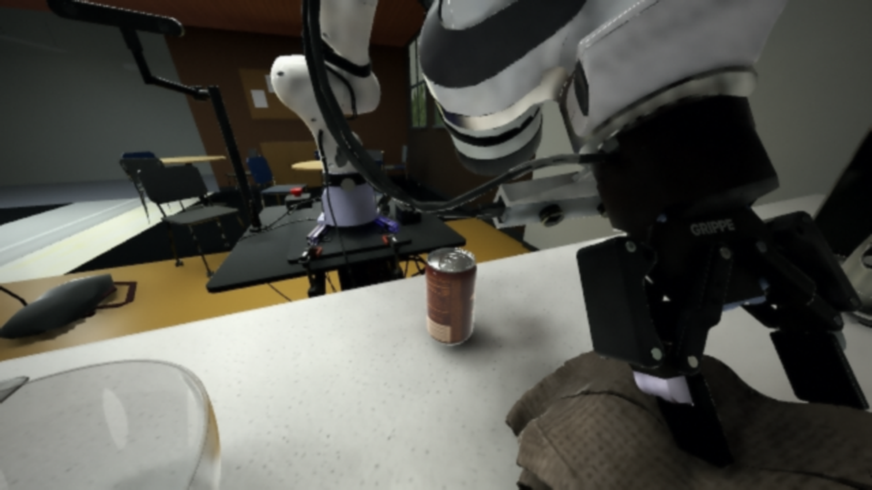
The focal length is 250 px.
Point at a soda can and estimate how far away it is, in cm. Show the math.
Position in the image: (442, 297)
Opposite edges: (450, 247), (450, 345)
Size in pixels = 345 − 247 = 98 px
True size ≈ 11.2 cm
Depth = focal length × true size / size in pixels = 250 × 11.2 / 98 = 28.6 cm
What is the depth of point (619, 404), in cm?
13.2
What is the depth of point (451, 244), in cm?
68.8
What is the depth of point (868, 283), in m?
0.333
